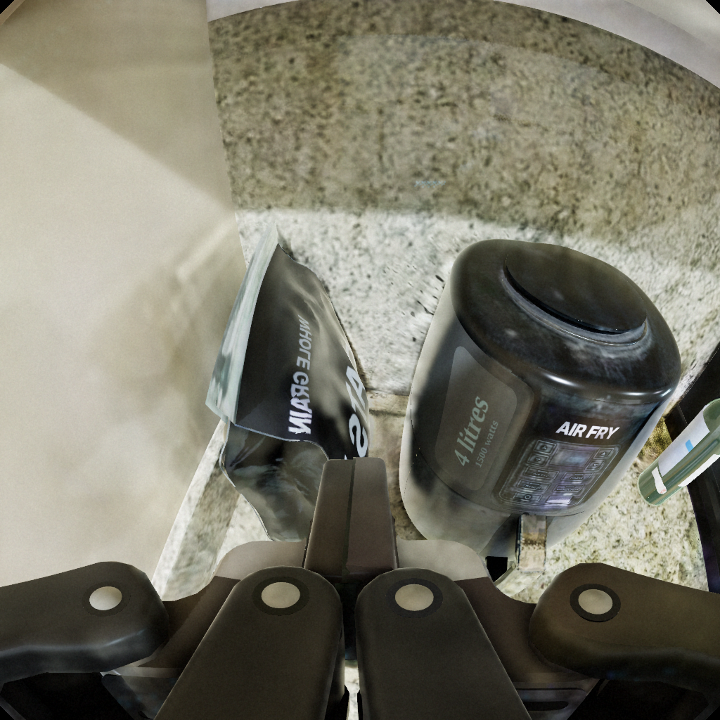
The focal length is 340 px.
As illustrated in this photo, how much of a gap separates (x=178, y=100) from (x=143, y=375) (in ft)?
0.914

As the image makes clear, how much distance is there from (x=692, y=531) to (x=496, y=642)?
0.703 meters

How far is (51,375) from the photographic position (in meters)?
0.176

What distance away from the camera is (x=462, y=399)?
255 millimetres

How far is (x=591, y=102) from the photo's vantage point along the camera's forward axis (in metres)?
0.233

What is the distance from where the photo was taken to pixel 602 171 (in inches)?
11.13

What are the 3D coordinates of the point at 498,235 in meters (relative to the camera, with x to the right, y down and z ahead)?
(0.167, -0.150, 0.373)

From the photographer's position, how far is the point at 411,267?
42.8 centimetres

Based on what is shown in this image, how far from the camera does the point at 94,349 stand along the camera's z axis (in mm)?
218

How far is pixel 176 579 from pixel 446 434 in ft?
1.102

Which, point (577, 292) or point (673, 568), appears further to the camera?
point (673, 568)

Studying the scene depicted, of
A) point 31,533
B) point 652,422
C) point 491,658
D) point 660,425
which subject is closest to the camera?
point 491,658

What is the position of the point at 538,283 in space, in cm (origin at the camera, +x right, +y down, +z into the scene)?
(13.9, -6.0, 24.0)

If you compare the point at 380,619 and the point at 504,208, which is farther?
the point at 504,208

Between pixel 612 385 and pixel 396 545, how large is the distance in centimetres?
21.0

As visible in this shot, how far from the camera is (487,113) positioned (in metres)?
0.277

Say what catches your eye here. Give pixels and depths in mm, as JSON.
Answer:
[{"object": "green glass bottle", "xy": [659, 483], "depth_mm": 370}, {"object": "black air fryer", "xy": [578, 368], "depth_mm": 192}, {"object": "black pouch", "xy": [317, 389], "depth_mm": 299}]

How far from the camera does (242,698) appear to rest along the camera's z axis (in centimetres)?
1.6
